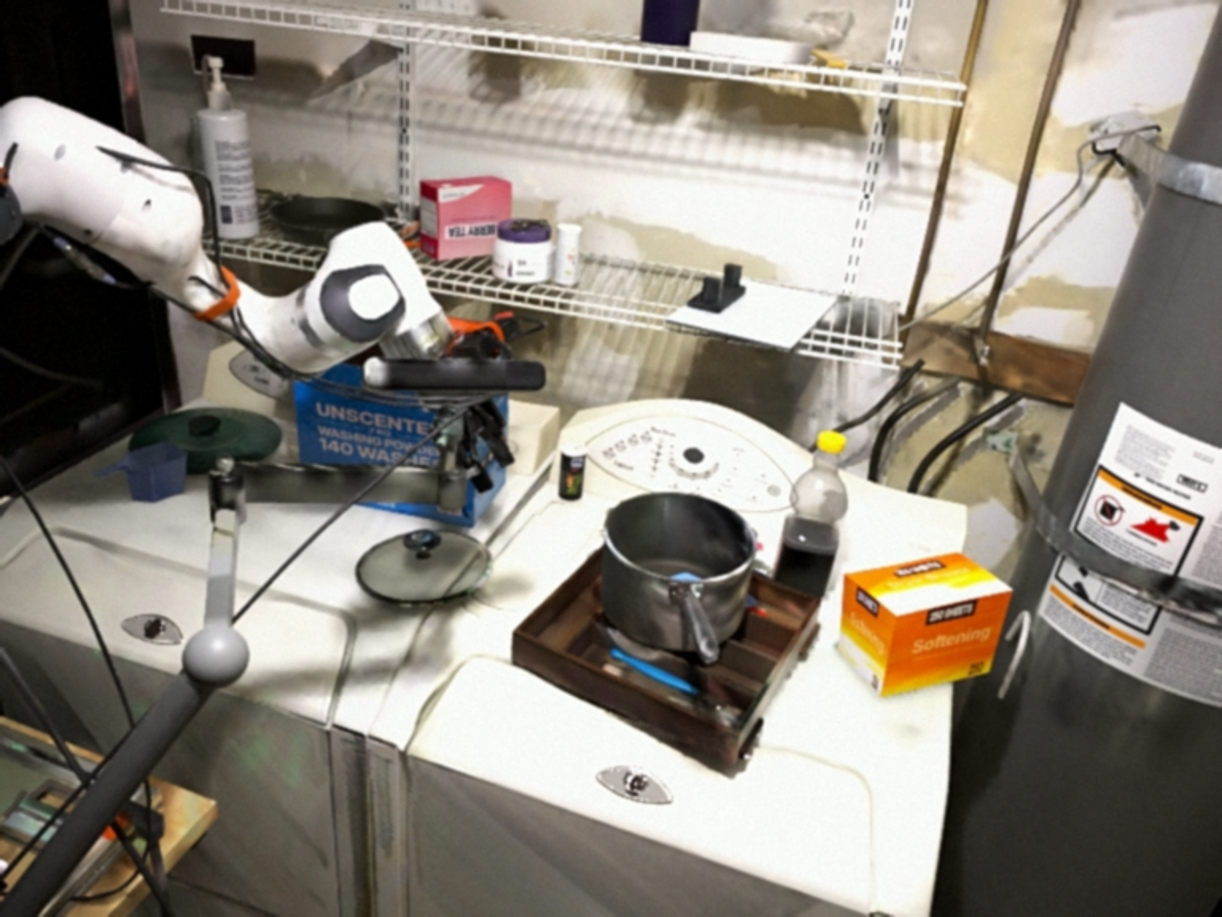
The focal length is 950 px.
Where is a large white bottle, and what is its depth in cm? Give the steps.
Pixel: (231, 179)
Endpoints: (220, 111), (236, 240)
Apparent span = √((236 − 220)² + (240 − 111)²) = 130 px
Physical span ≈ 21.1 cm
Depth = focal length × physical span / apparent span = 950 × 21.1 / 130 = 154.2 cm
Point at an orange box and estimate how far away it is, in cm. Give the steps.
Pixel: (915, 648)
Endpoints: (838, 640), (1006, 607)
Apparent span = √((1006 − 838)² + (640 − 607)²) = 171 px
Physical span ≈ 21.6 cm
Depth = focal length × physical span / apparent span = 950 × 21.6 / 171 = 120.0 cm
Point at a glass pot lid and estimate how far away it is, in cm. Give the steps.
Pixel: (435, 565)
Endpoints: (355, 567), (492, 567)
Apparent span = 492 − 355 = 137 px
Physical span ≈ 19.5 cm
Depth = focal length × physical span / apparent span = 950 × 19.5 / 137 = 135.2 cm
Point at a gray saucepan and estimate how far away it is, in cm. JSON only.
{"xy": [697, 618], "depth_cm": 102.2}
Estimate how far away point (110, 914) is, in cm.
100.0
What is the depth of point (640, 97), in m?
1.665
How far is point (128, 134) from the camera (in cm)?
189.9
